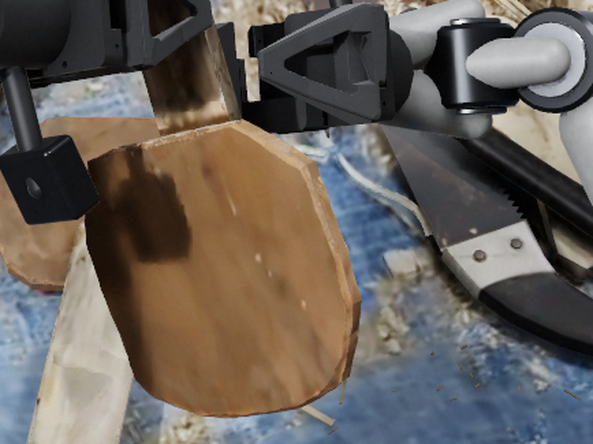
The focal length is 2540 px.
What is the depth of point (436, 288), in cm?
195.8
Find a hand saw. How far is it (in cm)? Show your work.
Location: (577, 324)
Opposite edges: (474, 297), (534, 233)
Span in pixels = sqrt((534 - 474)^2 + (297 - 233)^2) = 88 px
Real span ≈ 6.9 cm
Distance from the camera = focal length * real span / span in pixels = 2540 * 6.9 / 88 = 199.2 cm
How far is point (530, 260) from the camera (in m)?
1.95
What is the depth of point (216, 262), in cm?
142.7
